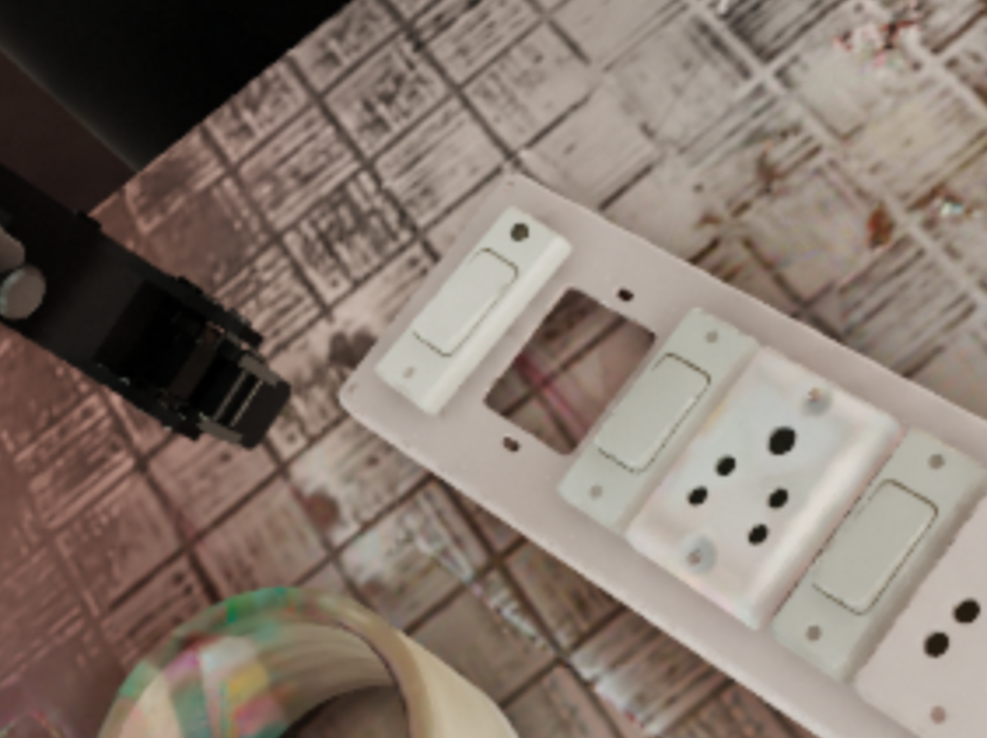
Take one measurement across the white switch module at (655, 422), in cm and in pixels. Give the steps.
Actual span ≈ 5.8 cm
Opposite edges: (588, 515), (727, 323)
Apparent span = sqrt((727 - 588)^2 + (515 - 323)^2) = 237 px
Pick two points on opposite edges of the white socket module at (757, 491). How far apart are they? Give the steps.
Actual span ≈ 5.7 cm
Opposite edges: (689, 585), (836, 384)
Apparent span = sqrt((836 - 689)^2 + (585 - 384)^2) = 249 px
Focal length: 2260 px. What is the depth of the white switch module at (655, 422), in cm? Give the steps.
Distance from the camera = focal length * actual span / apparent span = 2260 * 5.8 / 237 = 55.3 cm
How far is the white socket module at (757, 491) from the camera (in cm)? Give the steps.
Distance from the camera = focal length * actual span / apparent span = 2260 * 5.7 / 249 = 51.7 cm
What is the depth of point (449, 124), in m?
0.65
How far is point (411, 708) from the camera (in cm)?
49.9
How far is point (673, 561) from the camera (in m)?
0.52
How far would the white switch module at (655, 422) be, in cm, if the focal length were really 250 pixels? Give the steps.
Distance from the camera = focal length * actual span / apparent span = 250 * 5.8 / 237 = 6.1 cm
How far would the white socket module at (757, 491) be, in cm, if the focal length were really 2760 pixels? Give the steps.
Distance from the camera = focal length * actual span / apparent span = 2760 * 5.7 / 249 = 63.2 cm
